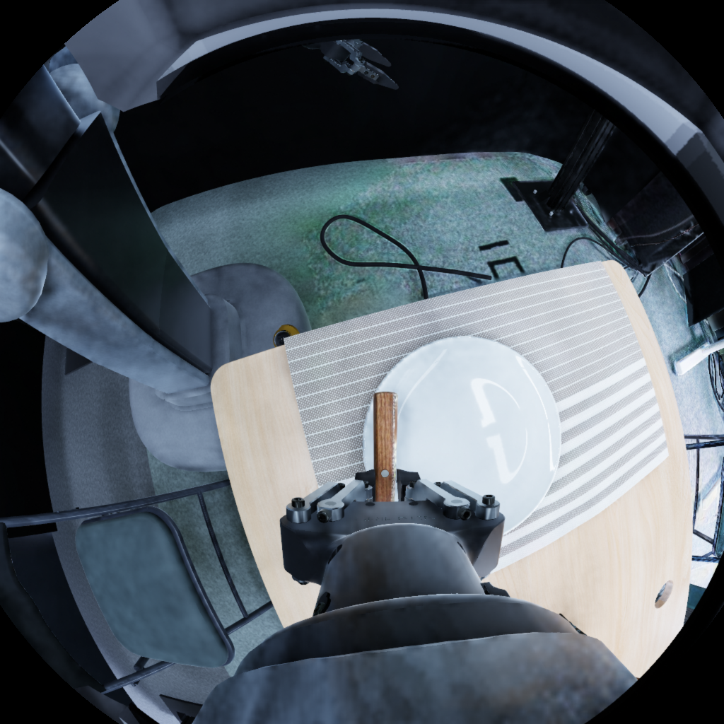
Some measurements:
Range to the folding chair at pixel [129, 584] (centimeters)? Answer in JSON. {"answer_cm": 36.3}
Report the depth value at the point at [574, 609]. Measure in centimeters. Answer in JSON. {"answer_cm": 21.2}
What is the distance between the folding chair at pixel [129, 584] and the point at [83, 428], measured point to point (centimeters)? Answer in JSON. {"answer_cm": 91.9}
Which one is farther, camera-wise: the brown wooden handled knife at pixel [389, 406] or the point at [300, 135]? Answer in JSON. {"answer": "point at [300, 135]"}
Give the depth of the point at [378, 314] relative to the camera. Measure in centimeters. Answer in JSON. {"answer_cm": 30.9}
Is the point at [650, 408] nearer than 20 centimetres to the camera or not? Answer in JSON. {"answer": false}
